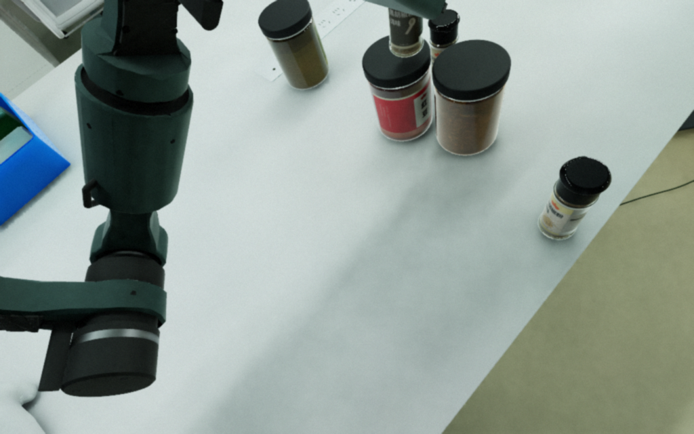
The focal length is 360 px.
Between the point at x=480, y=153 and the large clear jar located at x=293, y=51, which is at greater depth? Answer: the large clear jar located at x=293, y=51
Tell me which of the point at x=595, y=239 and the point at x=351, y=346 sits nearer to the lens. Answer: the point at x=351, y=346
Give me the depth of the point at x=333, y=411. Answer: 38.3 cm
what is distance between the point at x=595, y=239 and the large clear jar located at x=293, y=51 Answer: 108.8 cm
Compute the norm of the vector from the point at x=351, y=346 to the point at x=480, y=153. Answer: 30.7 cm
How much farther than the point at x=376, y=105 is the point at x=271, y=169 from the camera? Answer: 8.3 cm
